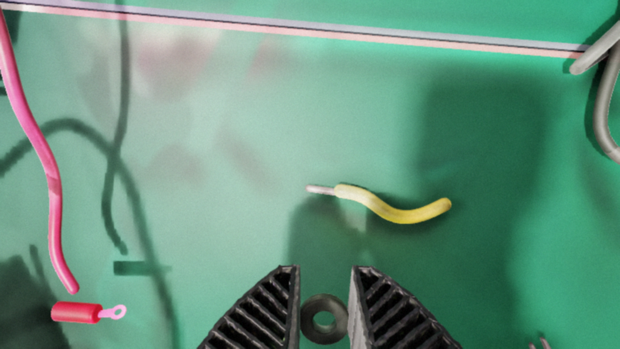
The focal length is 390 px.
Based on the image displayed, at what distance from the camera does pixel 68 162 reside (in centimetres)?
17.6

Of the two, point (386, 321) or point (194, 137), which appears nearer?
point (386, 321)

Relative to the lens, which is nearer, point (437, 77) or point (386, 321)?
point (386, 321)

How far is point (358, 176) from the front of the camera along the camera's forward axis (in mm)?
176

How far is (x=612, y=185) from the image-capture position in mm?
175

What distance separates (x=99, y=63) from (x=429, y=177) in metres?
0.151

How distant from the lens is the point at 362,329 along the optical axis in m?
0.097

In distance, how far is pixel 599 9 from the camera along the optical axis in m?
0.164

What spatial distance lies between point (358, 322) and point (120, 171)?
5.02 inches

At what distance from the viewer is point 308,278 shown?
184mm

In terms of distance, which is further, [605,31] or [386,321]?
[605,31]

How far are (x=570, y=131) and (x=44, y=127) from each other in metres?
0.230

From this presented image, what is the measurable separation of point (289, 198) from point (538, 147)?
0.366 feet

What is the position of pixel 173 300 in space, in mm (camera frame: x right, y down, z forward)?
(-64, 60, 186)

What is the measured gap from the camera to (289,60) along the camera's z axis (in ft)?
0.551

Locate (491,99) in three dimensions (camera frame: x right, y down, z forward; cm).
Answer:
(7.8, -3.2, 17.0)

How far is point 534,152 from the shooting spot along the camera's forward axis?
6.83 inches

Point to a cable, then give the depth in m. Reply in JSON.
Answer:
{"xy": [601, 128], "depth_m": 0.159}
